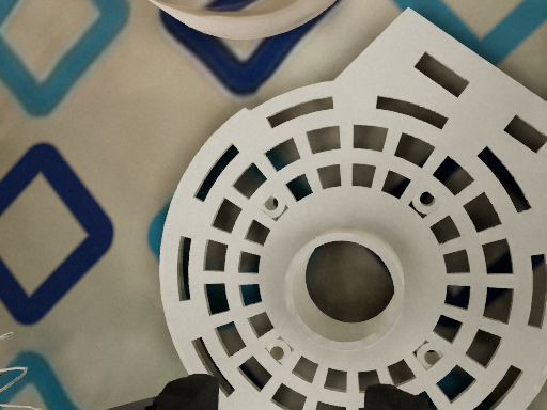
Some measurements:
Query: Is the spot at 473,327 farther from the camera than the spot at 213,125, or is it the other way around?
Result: spot at 213,125
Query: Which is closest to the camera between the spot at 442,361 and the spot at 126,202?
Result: spot at 442,361
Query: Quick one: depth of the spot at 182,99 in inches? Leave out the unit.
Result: 7.2
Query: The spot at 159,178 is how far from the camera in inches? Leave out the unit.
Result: 7.4
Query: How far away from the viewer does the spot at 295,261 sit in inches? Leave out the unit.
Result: 5.7
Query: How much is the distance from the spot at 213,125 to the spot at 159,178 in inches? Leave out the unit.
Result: 1.0
